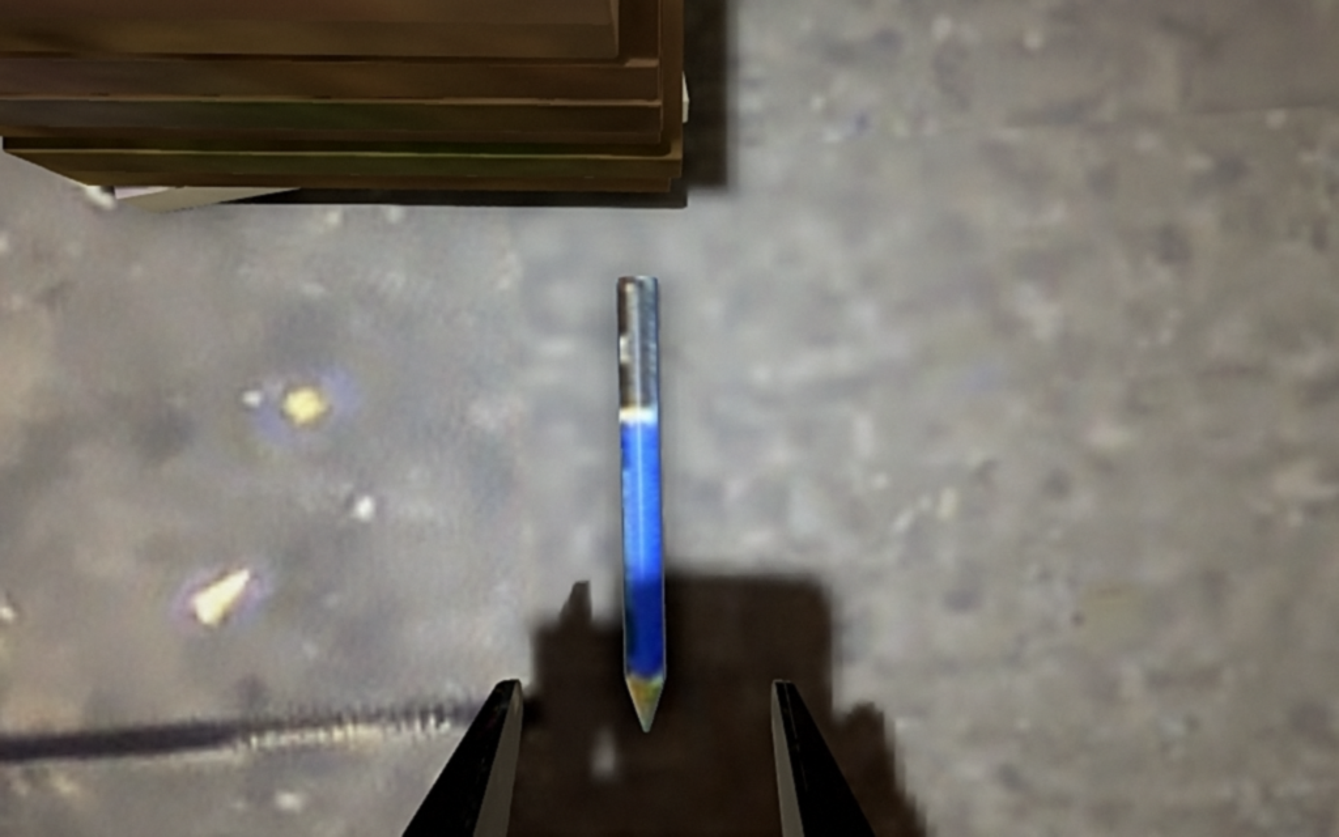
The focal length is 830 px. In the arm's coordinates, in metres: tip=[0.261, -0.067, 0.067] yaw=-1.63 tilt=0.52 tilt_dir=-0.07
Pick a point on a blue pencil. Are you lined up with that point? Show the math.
Blue pencil: pixel (638, 504)
Going straight down, the gripper lands at: (652, 598)
Offset right in the image: about -0.003 m
Offset up in the image: about 0.019 m
Image right, in the arm's axes = (cos(yaw), sin(yaw)) = (cos(-1.63), sin(-1.63)) = (-0.059, -0.998)
Image up, in the arm's axes = (-sin(yaw), cos(yaw)) = (0.998, -0.059)
Move = offset right * image right + offset up * image up = -0.003 * (-0.059, -0.998) + 0.019 * (0.998, -0.059) = (0.019, 0.002) m
Target = tip + move = (0.261, -0.067) + (0.019, 0.002) = (0.280, -0.065) m
Distance to move = sqrt(0.019^2 + 0.002^2) = 0.019 m
Lined up (within 0.02 m)? 0.019 < 0.02, so yes
